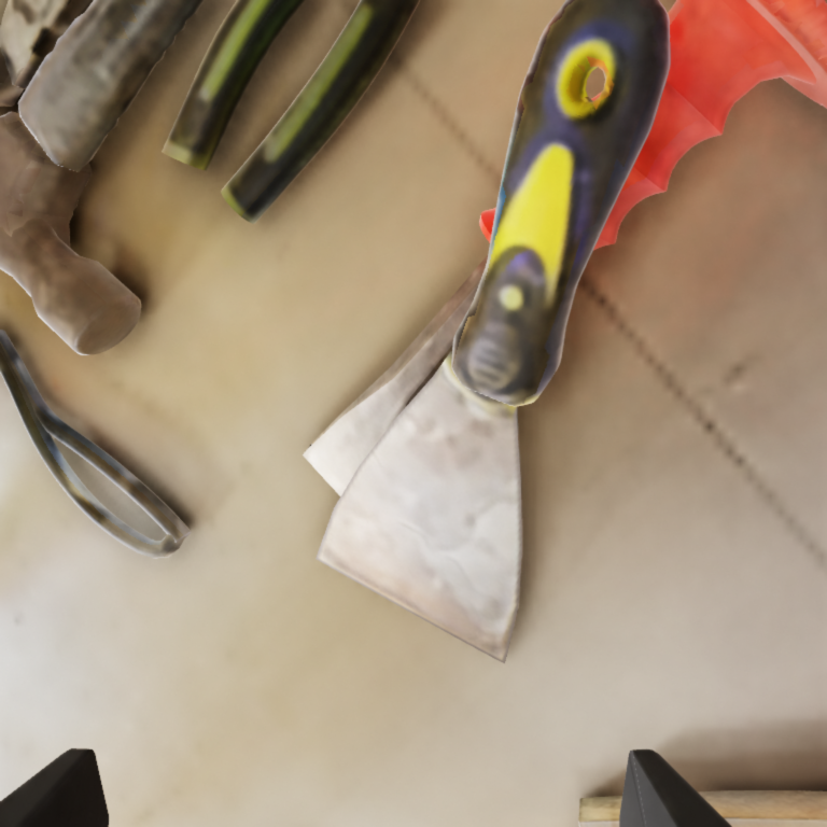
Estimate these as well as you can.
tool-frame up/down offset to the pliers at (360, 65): 8.8 cm up
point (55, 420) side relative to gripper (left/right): left
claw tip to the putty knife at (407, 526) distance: 16.1 cm
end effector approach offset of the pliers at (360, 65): 19.1 cm
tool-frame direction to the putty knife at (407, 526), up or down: down
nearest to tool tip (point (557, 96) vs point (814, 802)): point (557, 96)
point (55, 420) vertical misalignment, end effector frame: 3.9 cm down
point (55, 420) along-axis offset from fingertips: 20.5 cm
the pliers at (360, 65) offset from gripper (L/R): 1.0 cm left
